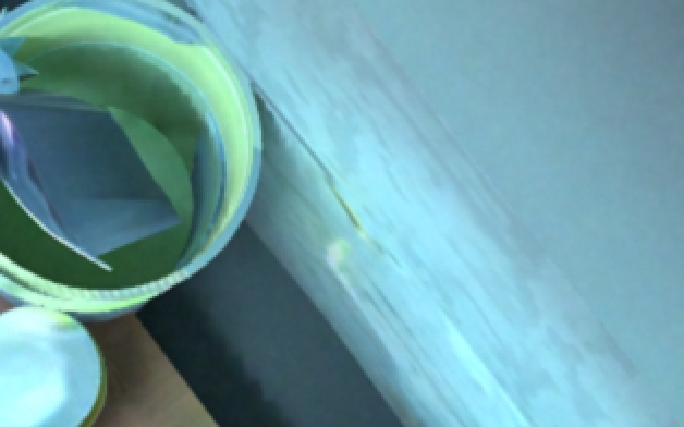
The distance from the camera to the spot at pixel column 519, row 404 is 67.1 cm.
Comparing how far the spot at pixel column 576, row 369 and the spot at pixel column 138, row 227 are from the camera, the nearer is the spot at pixel column 576, row 369.
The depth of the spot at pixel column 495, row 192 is 52.6 cm.
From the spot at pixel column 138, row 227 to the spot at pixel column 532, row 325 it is 21.1 cm.
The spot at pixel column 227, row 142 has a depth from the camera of 73.9 cm.
